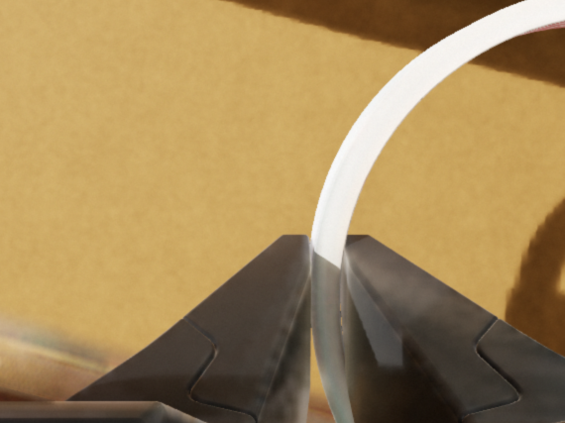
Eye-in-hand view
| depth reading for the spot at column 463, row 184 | 203 mm |
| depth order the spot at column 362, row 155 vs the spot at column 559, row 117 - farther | the spot at column 559, row 117 |
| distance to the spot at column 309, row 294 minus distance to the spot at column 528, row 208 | -120 mm |
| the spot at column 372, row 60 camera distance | 198 mm |
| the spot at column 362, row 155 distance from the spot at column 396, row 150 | 116 mm |
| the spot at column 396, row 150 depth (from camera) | 202 mm |
